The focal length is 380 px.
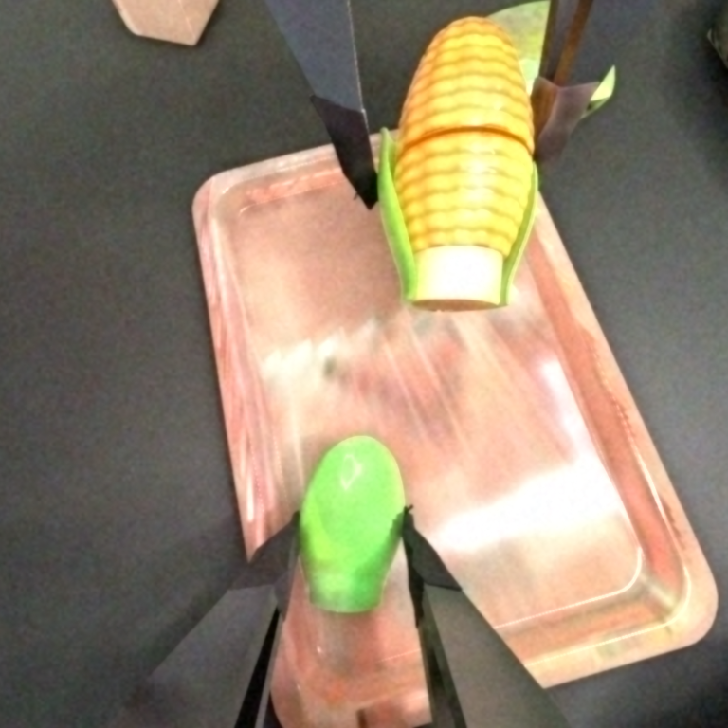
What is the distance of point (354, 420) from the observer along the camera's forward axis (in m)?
0.149

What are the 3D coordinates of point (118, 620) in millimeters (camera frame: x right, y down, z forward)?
(-89, 93, 136)

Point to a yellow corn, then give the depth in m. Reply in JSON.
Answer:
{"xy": [437, 228], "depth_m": 0.095}

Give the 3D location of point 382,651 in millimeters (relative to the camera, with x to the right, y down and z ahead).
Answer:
(6, 99, 129)

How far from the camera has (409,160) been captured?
0.318 feet

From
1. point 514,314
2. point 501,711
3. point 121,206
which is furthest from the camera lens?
point 121,206

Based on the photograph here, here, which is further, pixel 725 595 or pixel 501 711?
pixel 725 595

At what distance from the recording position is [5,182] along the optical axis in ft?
0.609

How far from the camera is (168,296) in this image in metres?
0.168

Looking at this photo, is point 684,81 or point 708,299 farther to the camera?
point 684,81

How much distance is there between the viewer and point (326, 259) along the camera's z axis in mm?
168

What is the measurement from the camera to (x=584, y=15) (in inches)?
3.29

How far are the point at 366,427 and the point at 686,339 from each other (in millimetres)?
138

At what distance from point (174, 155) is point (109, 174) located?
0.033 meters

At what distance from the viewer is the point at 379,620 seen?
0.432ft

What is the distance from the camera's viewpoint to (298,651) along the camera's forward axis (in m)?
0.124

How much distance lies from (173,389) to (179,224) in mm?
79

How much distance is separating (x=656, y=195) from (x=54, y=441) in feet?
0.932
